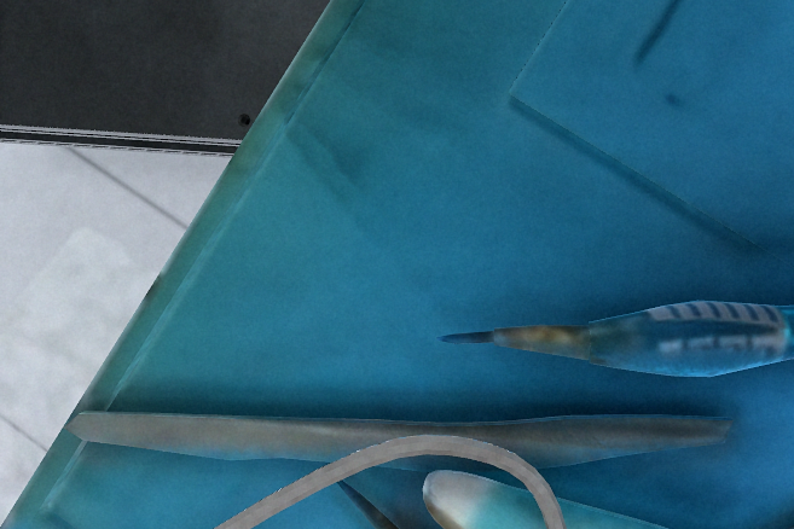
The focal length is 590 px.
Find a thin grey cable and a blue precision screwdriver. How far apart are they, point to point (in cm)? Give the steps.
Thin grey cable: pixel (248, 517), depth ≈ 9.3 cm
Blue precision screwdriver: pixel (712, 336), depth ≈ 10.1 cm
Difference in the image plane ≈ 8.1 cm
Depth difference = 10.1 - 9.3 = 0.8 cm
Total distance = √(difference in the image plane² + depth difference²) = √(8.1² + 0.8²) = 8.1 cm
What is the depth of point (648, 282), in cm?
11.6
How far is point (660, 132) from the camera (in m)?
0.117
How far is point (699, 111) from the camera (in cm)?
11.7
